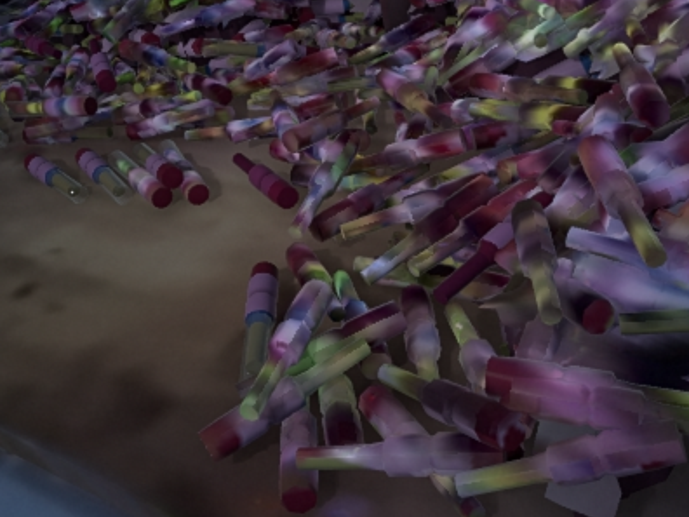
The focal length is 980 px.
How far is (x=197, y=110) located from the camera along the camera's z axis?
1.608 feet

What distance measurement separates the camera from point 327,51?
487 mm

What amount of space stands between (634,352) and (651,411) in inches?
1.01

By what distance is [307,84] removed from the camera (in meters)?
0.49

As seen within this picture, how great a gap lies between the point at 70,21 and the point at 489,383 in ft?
1.58

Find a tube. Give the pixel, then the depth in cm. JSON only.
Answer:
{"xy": [294, 483], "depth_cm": 27.0}

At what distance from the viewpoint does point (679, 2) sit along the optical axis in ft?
1.20

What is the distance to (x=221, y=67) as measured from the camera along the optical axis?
0.56m

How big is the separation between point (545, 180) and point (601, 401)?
117 mm

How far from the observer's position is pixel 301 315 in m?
0.31

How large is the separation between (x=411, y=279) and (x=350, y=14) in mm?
292

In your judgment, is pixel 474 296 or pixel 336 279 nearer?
pixel 474 296

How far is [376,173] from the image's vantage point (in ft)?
1.32

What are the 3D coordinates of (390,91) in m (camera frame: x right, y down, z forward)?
(0.020, -0.074, 0.428)

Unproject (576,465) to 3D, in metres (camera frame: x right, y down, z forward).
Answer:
(0.056, 0.049, 0.238)

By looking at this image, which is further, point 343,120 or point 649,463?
point 343,120

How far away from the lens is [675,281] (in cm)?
26.4
